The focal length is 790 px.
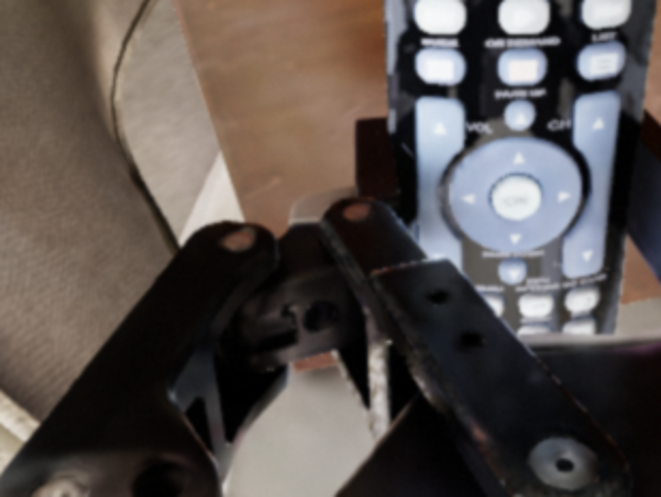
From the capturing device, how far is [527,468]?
0.076 meters

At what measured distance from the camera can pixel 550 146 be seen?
5.64 inches

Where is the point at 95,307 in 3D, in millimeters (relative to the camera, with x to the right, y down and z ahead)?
(-83, 19, 289)

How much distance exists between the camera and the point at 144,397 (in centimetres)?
9.4

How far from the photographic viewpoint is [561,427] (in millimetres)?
79

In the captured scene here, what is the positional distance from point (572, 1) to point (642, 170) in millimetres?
37

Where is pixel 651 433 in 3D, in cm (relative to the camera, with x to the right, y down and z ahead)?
(3.4, 1.9, 8.6)

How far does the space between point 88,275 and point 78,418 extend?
21.0cm

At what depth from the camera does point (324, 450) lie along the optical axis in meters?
0.357

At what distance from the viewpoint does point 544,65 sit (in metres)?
0.134

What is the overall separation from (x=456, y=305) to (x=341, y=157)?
22.2 cm

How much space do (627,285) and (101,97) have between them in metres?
0.264

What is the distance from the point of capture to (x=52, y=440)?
0.089m

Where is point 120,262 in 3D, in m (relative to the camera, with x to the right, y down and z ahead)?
(-0.082, 0.004, 0.316)

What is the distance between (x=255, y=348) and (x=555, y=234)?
65 millimetres

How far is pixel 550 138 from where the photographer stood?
143 mm

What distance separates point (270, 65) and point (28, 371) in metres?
0.133

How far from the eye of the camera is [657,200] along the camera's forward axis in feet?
0.465
